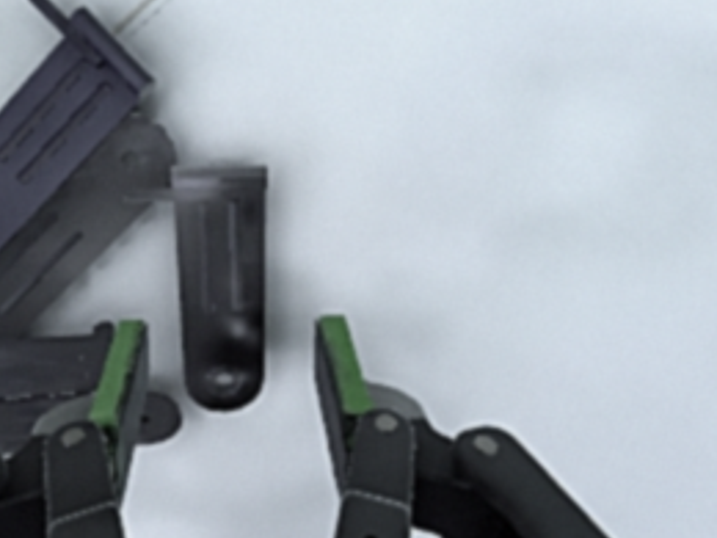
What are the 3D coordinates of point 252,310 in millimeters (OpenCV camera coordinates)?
(-40, 13, 191)

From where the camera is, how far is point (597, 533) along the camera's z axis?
0.106 m

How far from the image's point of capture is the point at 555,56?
0.183 meters

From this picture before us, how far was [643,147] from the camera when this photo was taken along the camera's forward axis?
0.205 metres

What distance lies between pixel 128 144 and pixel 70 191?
0.082ft

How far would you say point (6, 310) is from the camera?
169 mm

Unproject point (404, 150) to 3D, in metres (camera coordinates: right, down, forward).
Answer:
(0.013, -0.042, 0.185)

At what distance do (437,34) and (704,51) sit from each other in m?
0.090

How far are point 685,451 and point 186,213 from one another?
235 mm

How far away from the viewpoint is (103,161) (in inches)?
6.16

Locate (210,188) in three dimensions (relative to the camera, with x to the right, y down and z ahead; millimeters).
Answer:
(-47, -26, 160)

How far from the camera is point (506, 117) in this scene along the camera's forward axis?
0.618 ft

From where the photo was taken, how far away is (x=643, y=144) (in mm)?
205

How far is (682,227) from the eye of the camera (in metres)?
0.223

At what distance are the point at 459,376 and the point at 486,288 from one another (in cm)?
3.9

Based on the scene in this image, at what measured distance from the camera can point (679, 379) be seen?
25.4cm
